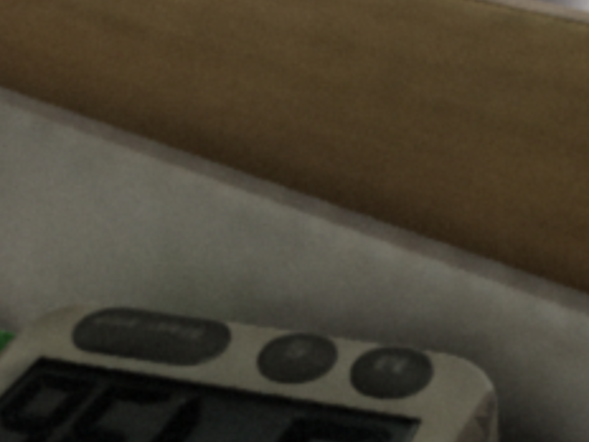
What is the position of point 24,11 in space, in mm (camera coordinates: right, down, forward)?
(-55, -43, 237)

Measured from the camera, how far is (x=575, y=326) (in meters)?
0.16

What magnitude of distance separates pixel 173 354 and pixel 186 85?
6.2 cm

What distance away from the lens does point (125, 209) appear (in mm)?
216

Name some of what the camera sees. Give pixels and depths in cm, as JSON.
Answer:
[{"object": "drawer", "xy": [384, 95], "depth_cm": 18.2}]

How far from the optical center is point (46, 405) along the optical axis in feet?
0.55

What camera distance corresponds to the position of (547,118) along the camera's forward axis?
0.16 m

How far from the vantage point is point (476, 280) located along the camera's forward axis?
0.17 metres

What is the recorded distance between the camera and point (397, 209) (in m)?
0.19

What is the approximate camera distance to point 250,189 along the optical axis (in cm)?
19.8

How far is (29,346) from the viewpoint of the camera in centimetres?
17.9

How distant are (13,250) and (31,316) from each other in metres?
0.01

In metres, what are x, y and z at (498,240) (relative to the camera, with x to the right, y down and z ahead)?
(0.033, 0.003, 0.174)
